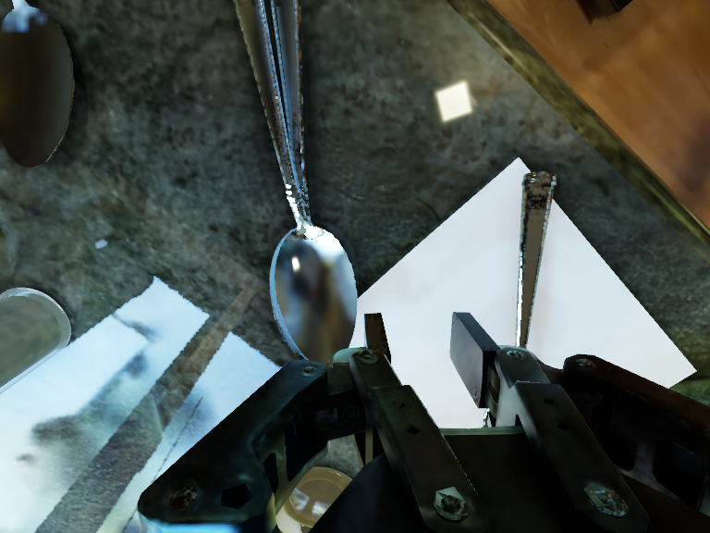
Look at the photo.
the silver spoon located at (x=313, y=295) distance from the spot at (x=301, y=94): 0.096 m.
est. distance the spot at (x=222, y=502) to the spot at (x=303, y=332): 0.129 m.
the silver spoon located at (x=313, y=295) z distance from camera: 0.205 m.
